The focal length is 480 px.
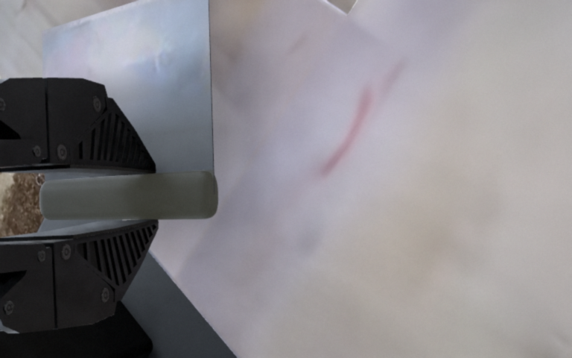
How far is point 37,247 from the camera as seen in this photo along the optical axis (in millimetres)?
125

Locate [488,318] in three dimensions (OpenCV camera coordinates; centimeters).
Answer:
(6.5, 4.5, 15.5)

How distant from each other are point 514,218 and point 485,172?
1.7cm

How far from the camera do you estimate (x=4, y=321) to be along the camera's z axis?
11.3 centimetres

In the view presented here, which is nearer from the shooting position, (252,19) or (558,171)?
(558,171)

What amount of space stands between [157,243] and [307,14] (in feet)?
0.407

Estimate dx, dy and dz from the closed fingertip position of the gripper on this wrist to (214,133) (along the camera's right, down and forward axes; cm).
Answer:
(3.8, -2.8, 0.3)

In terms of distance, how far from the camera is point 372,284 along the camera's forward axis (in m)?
0.175

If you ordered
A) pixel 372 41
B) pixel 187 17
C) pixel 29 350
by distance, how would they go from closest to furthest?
pixel 372 41 < pixel 187 17 < pixel 29 350

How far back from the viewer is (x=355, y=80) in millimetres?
178

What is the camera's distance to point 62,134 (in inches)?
5.50

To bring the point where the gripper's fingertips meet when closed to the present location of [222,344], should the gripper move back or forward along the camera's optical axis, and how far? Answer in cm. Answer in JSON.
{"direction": "forward", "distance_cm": 51.4}

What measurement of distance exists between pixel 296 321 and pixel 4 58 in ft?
0.782

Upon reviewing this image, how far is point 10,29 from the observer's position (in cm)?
28.7

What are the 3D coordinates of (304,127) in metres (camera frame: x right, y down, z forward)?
(0.007, -0.020, 0.188)

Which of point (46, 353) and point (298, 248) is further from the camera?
point (46, 353)

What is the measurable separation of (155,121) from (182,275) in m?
0.070

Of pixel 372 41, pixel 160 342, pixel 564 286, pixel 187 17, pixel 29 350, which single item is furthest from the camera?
pixel 160 342

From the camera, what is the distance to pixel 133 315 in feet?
2.669

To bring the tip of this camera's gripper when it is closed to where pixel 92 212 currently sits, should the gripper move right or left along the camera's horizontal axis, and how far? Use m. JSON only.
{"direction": "left", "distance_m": 0.020}

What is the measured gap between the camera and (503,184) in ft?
0.502

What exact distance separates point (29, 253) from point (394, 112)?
0.399 ft

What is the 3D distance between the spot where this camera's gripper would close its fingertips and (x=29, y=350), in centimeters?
57.5

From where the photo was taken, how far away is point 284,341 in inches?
7.61

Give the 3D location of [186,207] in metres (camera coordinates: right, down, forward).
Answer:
(-0.040, 0.012, 0.193)

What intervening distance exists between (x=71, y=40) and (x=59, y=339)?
59.3 cm

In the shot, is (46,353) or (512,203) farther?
(46,353)
